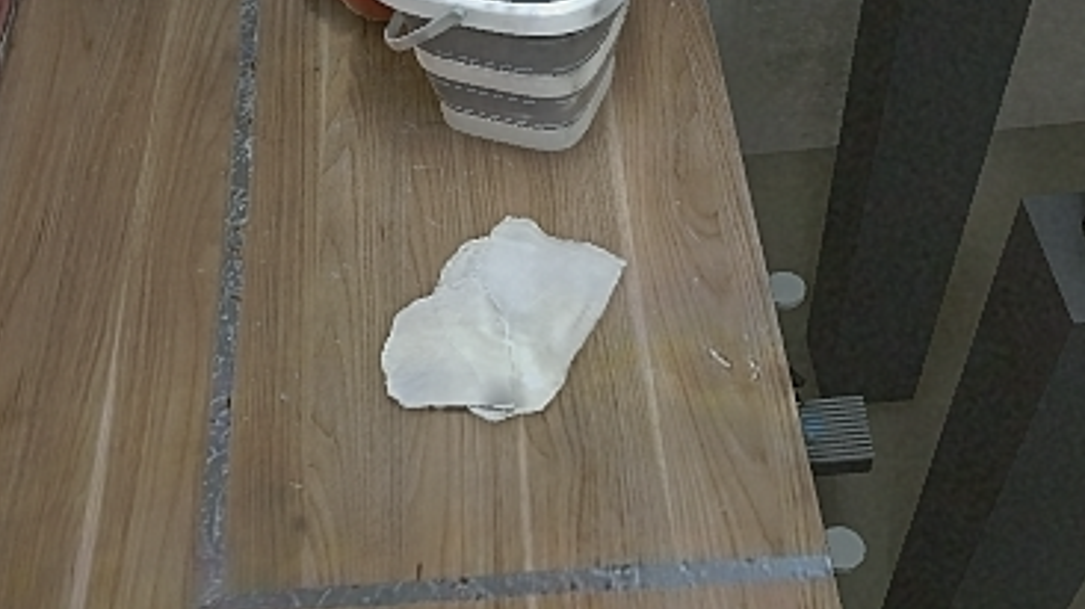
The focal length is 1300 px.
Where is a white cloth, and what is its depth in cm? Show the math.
Pixel: (436, 356)
Edges: (432, 294), (572, 360)
Size in pixels = sqrt((572 - 432)^2 + (360 - 294)^2) = 155 px
Actual size: about 13.4 cm
Depth = focal length * actual size / size in pixels = 1300 * 13.4 / 155 = 112.4 cm
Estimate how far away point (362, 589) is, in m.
0.967
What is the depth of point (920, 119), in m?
1.555
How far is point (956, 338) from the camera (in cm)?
210.1
